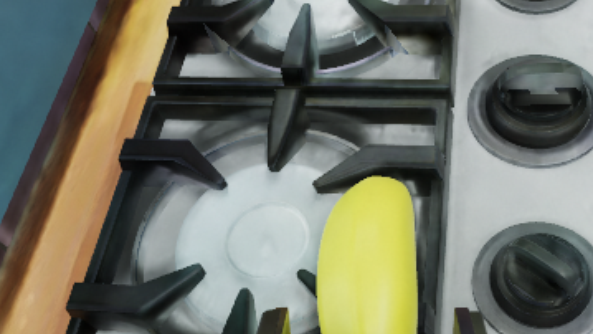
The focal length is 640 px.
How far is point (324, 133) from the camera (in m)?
0.274
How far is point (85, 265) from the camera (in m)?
0.278
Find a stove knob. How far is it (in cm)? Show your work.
Location: (540, 275)
Edges: (541, 233), (541, 328)
Apparent size = 328 - 233 = 95 px
True size ≈ 3.4 cm
Depth = focal length * true size / apparent size = 640 * 3.4 / 95 = 22.9 cm
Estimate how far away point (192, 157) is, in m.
0.257
